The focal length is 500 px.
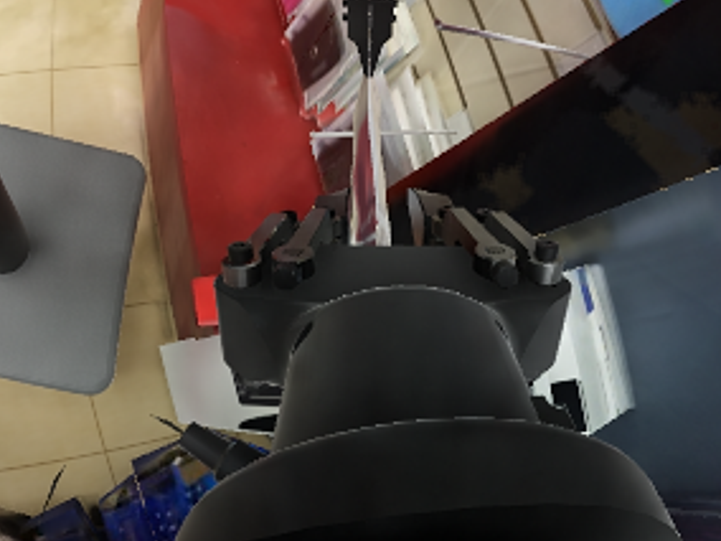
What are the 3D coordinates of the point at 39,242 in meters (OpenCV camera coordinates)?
(-0.700, -0.042, 0.930)

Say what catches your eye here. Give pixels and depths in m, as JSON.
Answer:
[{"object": "plastic packet", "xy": [366, 219], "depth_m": 0.261}]

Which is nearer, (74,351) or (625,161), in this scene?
(625,161)

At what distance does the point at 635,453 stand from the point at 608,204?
1.355 ft

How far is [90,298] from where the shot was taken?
971mm

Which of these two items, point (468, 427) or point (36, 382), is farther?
point (36, 382)

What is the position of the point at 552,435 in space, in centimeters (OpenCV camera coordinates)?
(1.9, 1.7, 4.6)

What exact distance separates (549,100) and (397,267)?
32.6 cm

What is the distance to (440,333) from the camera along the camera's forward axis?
0.264 ft

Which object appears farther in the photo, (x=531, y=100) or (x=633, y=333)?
(x=633, y=333)

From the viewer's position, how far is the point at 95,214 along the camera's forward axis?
1004mm

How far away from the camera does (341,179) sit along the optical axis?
0.969 metres

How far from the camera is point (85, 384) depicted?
93.3 centimetres

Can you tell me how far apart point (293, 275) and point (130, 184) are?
1.089m

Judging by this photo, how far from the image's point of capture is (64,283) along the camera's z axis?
94.7cm

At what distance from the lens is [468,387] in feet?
0.224

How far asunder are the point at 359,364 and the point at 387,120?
2.589 feet

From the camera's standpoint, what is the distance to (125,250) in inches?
40.51
